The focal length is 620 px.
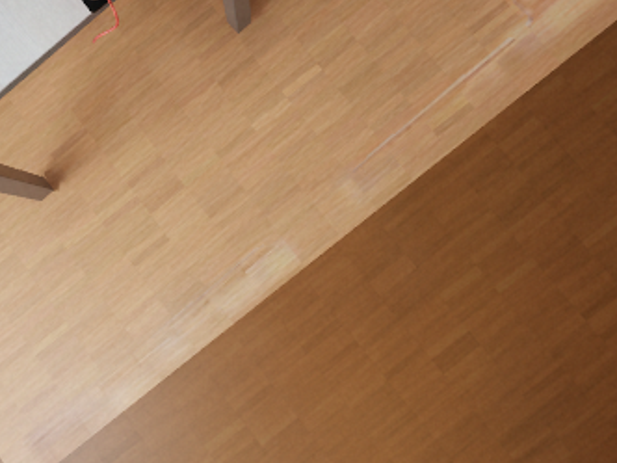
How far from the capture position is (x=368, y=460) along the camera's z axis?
1674mm

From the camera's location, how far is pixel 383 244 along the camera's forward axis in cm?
169.1

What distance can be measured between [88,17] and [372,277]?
1.015 meters

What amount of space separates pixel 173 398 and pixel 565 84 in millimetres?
1325

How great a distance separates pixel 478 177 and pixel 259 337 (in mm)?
714

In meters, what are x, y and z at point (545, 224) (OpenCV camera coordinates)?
(0.600, -0.023, 1.717)

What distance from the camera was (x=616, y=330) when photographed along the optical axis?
1.721 metres

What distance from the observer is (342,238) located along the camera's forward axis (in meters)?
1.684

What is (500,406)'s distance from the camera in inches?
66.85

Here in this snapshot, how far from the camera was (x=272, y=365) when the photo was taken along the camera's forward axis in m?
1.664

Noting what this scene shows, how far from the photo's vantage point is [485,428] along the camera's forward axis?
1694mm

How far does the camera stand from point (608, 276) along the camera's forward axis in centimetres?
172.3

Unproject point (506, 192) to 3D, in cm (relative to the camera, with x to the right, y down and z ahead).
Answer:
(50.5, -10.6, 171.3)

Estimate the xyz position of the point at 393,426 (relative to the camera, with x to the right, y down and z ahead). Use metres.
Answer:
(0.209, 0.503, 1.680)

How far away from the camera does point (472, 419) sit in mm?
1693

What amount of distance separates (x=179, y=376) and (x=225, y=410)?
0.151m

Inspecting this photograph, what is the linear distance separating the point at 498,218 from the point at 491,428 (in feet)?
1.766

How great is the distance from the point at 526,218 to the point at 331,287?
0.534 metres
